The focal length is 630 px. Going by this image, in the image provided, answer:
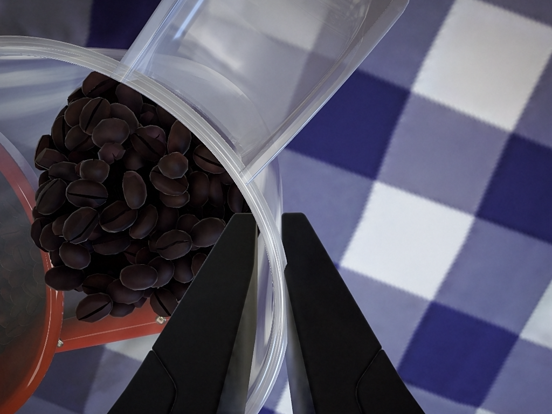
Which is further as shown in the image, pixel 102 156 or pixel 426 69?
pixel 426 69

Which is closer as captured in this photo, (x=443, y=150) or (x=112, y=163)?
(x=112, y=163)

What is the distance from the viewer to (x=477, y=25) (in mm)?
237

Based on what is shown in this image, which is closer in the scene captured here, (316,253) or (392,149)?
(316,253)

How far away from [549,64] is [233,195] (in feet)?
0.488

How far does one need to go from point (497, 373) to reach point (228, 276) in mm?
226

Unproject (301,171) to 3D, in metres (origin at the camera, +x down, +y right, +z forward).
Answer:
(-0.015, 0.011, 0.261)

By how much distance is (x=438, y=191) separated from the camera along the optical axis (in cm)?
25.9

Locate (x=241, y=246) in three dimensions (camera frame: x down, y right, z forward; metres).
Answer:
(0.006, -0.006, 0.102)

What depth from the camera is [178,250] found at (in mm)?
155

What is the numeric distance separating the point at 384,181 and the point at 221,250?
0.169 metres

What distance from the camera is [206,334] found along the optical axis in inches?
3.36

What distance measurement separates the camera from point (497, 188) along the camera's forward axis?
0.257 meters

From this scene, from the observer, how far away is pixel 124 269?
15.6cm

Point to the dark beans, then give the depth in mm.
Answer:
(156, 204), 159 mm

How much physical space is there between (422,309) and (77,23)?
0.188 metres

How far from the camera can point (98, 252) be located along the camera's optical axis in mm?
159

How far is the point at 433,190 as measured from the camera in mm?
259
